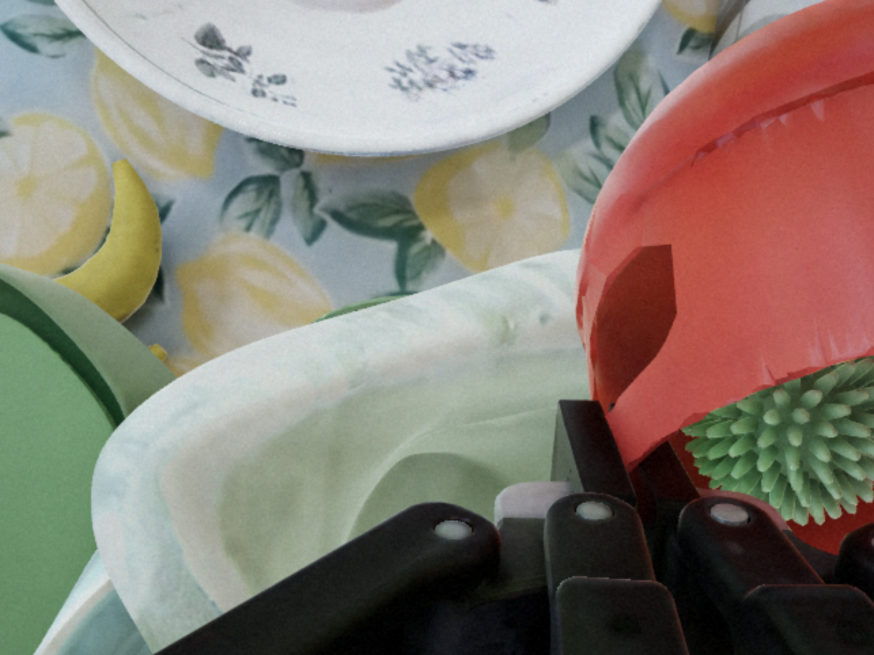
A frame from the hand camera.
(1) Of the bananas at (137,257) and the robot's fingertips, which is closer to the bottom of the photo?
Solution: The robot's fingertips
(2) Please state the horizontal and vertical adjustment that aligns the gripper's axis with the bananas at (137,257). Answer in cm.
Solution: Left 16.2 cm, down 3.2 cm
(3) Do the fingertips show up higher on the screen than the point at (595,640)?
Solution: Yes
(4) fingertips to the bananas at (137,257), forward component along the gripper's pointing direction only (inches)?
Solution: Approx. 10.6 in
